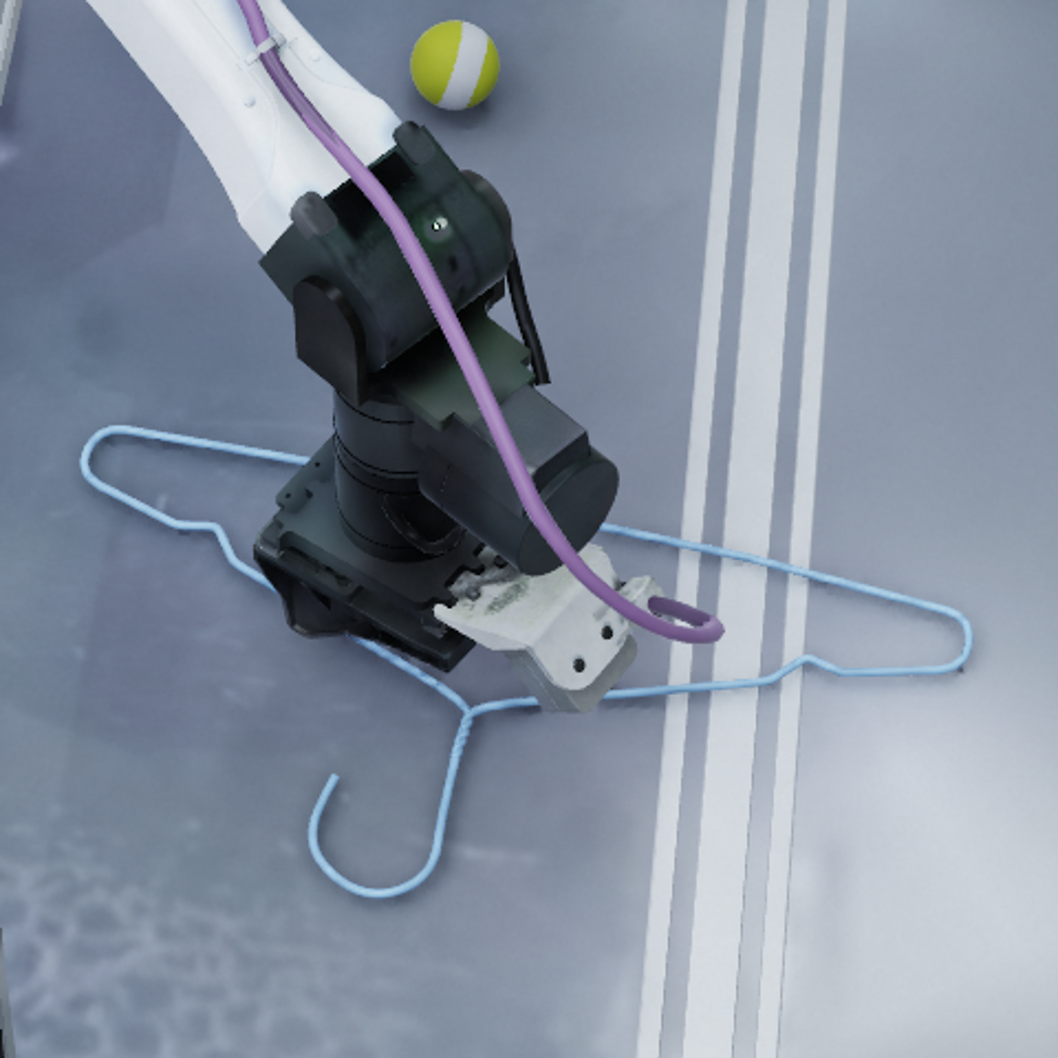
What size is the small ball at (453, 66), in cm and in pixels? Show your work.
Actual size ~ 4.2 cm
Opposite edges: (423, 96), (487, 33)
Size in the image = sqrt((487 - 423)**2 + (96 - 33)**2) = 90 px
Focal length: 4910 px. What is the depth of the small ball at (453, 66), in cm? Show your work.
Distance = focal length * actual size / size in the image = 4910 * 4.2 / 90 = 229.1 cm
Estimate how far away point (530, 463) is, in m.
1.889
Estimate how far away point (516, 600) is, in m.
1.994
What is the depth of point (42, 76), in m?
2.326
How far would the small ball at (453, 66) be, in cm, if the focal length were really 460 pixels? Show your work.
Distance = focal length * actual size / size in the image = 460 * 4.2 / 90 = 21.5 cm
